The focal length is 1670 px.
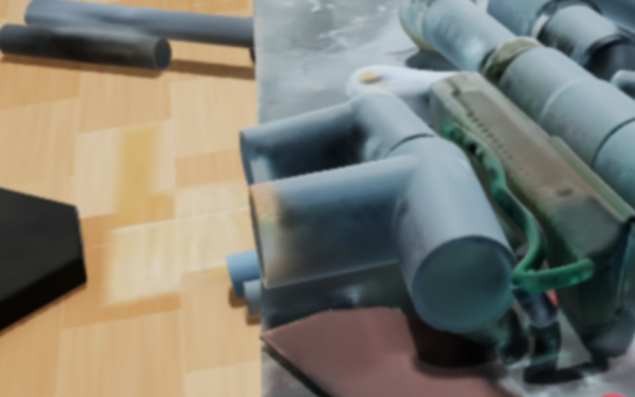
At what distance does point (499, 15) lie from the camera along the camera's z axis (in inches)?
23.57

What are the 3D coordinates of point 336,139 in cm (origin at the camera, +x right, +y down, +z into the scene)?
(0.6, -1.9, 53.0)

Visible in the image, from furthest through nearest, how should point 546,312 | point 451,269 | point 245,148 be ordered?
1. point 245,148
2. point 451,269
3. point 546,312

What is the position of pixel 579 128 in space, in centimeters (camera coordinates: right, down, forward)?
(7.8, -2.1, 49.6)

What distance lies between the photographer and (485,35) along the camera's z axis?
22.53 inches

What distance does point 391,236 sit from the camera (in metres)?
0.476

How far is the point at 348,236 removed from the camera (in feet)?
1.554

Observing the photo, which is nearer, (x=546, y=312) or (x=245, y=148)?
(x=546, y=312)

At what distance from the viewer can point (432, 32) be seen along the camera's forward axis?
606 mm

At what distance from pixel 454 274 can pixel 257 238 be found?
2.42 inches

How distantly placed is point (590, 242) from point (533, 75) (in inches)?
3.94

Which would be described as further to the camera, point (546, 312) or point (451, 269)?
point (451, 269)

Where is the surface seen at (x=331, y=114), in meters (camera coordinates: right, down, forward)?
(0.005, -0.027, 0.535)

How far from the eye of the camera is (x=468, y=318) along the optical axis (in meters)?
0.456

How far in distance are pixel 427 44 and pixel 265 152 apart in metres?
0.123

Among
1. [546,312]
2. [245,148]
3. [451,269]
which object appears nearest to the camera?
[546,312]

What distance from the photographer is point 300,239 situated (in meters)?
0.472

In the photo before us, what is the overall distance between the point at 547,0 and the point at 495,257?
143mm

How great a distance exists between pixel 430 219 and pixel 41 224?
0.730 m

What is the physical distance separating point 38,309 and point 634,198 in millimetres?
684

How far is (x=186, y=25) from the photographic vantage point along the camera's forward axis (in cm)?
140.7

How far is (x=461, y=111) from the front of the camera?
0.530 metres
